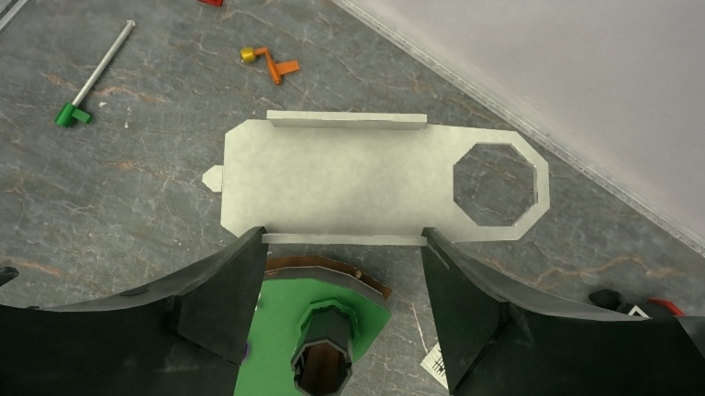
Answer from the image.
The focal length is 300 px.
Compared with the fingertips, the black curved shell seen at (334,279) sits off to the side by 16 mm left.
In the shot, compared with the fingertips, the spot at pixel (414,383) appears lower.
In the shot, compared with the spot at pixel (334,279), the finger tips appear higher.
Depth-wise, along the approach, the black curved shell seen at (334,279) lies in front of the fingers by 54 mm.
